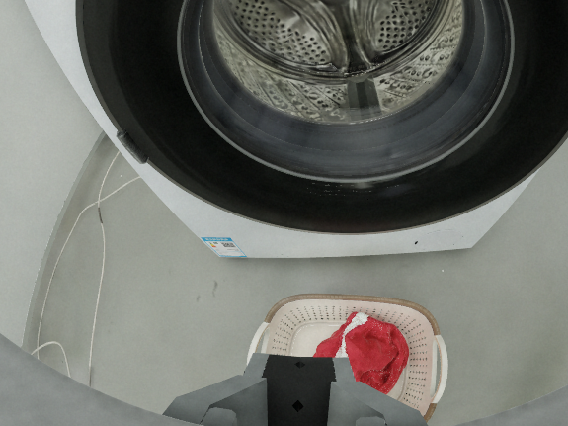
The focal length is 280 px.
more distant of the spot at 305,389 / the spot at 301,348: the spot at 301,348
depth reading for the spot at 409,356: 0.472 m
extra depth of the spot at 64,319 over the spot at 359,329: 0.220 m
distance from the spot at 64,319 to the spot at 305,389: 0.996 m
